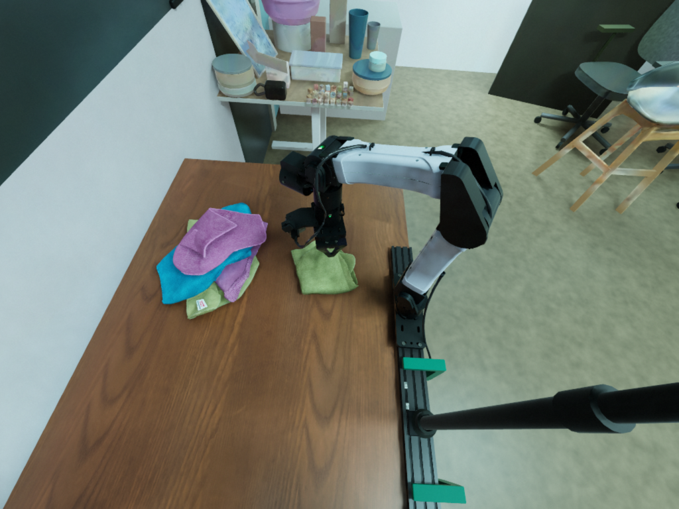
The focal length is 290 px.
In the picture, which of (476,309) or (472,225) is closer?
(472,225)

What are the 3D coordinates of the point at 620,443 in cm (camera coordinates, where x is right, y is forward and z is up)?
(124.3, 126.8, -83.5)

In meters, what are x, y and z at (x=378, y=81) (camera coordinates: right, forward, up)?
(0.174, 1.285, 0.778)

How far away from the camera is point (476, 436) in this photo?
1.25 m

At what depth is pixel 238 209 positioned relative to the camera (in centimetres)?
88.1

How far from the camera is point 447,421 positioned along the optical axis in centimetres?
45.4

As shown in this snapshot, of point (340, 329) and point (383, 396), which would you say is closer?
point (383, 396)

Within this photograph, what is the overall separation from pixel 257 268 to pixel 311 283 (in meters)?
0.17

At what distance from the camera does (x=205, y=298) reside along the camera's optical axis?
2.408 feet

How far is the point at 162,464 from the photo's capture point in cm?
56.5

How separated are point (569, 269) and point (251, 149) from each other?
2.13 m

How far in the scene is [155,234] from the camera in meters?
0.86

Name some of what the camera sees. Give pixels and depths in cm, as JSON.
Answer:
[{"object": "teal cup", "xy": [354, 39], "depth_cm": 146.6}, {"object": "light blue box lid", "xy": [317, 57], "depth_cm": 137.0}, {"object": "big bowl lid", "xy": [370, 75], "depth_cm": 128.0}, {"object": "purple cloth", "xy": [208, 254], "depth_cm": 73.9}, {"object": "blue cloth", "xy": [180, 285], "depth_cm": 73.5}, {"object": "round container lid", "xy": [243, 64], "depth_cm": 122.2}]

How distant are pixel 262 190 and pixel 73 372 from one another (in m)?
0.68

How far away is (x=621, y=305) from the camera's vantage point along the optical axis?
1.64 meters

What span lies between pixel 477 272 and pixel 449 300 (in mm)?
286

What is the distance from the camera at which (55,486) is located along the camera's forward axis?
1.768ft
